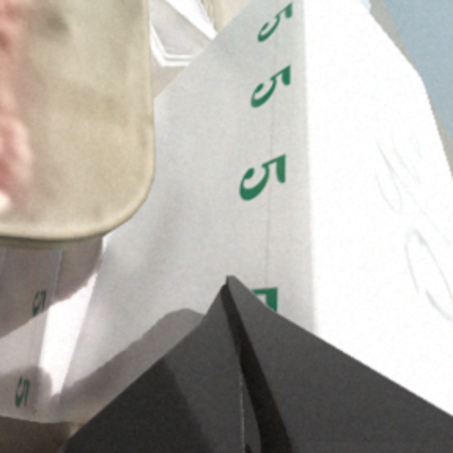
1. Which is closer to the end-of-arm tool, pixel [74, 419] or pixel [309, 154]?
pixel [309, 154]
